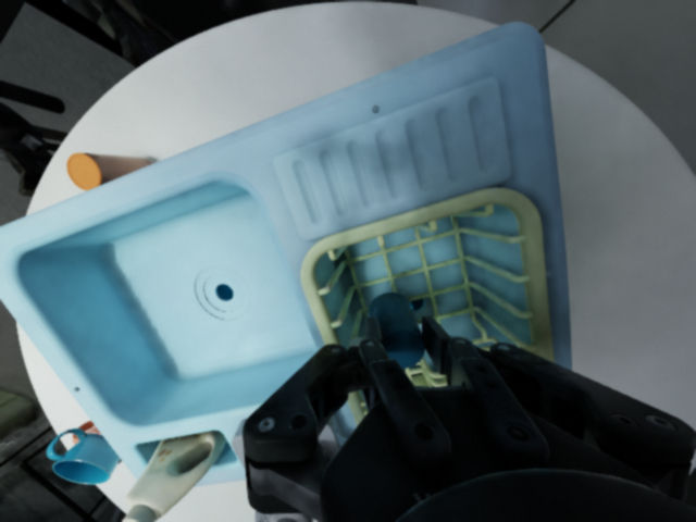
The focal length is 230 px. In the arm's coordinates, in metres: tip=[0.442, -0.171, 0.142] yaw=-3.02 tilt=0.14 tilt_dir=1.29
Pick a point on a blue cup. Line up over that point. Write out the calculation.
Blue cup: at (100, 456)
Spot straight below the gripper: (391, 300)
Offset right in the picture ≈ -0.337 m
Offset up in the picture ≈ -0.192 m
Picture right, in the arm's axes = (cos(yaw), sin(yaw)) = (cos(-3.02), sin(-3.02)) = (-0.993, -0.121)
Picture up, in the arm's axes = (-sin(yaw), cos(yaw)) = (0.121, -0.993)
Move = offset right * picture right + offset up * picture up = -0.337 * (-0.993, -0.121) + (-0.192) * (0.121, -0.993) = (0.311, 0.231) m
New position = tip + move = (0.442, -0.171) + (0.311, 0.231) = (0.753, 0.060) m
Length of the move = sqrt(0.311^2 + 0.231^2) = 0.387 m
Lined up before the move (within 0.02 m)? 0.387 >= 0.02, so no
